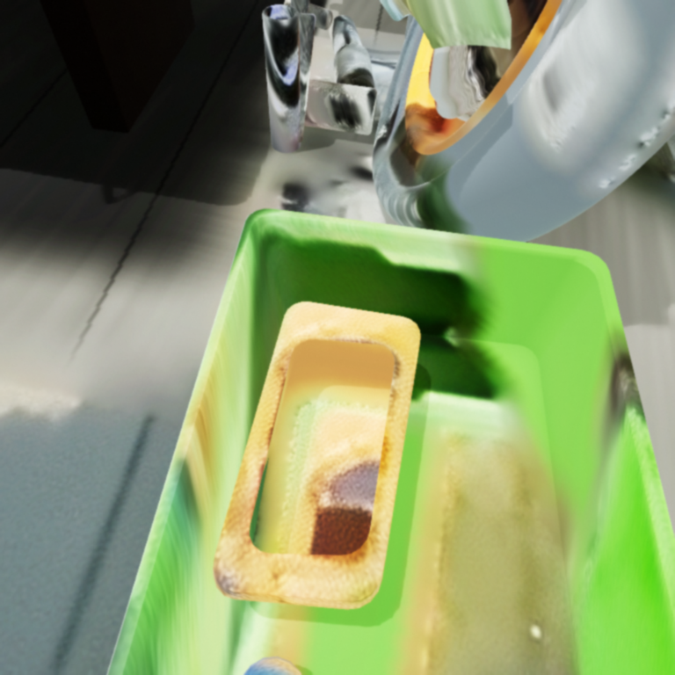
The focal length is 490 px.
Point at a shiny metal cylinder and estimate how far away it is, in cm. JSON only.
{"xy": [288, 93], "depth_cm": 50.1}
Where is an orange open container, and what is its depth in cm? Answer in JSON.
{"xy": [349, 418], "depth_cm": 37.7}
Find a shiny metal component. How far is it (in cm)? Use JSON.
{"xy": [346, 110], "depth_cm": 54.6}
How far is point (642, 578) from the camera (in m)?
0.25
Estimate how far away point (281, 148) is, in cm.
55.5
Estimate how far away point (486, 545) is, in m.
0.33
